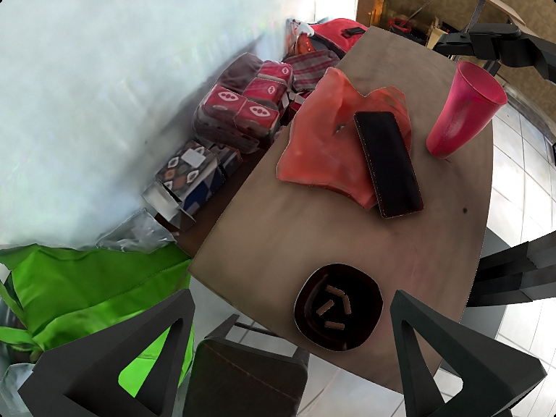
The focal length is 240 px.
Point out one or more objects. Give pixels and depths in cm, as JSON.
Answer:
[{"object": "red packs", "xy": [241, 125], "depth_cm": 58.6}, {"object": "small patterned box", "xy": [199, 163], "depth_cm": 60.4}, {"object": "tall pink plastic cup", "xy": [462, 116], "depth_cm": 24.2}, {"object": "clear plastic bag", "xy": [130, 238], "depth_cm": 55.5}, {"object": "small dark ashtray", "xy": [308, 304], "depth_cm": 26.5}]

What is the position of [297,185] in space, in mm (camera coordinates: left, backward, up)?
(-29, -346, 33)

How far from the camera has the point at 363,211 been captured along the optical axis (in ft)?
1.065

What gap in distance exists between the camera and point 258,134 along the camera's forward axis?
1.918 feet

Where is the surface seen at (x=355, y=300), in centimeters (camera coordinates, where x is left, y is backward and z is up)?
(-9.8, -27.5, -11.6)

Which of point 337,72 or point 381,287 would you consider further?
point 337,72

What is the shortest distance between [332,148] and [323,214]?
0.328 ft

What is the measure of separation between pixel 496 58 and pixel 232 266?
2.824 feet

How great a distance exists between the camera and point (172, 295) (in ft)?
0.308

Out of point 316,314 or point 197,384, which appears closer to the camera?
point 316,314

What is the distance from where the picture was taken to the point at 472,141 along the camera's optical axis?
0.358 meters

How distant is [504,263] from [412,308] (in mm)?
709

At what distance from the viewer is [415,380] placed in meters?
0.070

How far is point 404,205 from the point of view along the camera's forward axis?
1.002 ft

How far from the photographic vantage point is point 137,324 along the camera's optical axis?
0.066m

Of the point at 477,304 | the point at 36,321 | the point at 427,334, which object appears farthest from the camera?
the point at 477,304

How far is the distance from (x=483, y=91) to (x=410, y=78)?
22.6 cm

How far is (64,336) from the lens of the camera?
256 millimetres
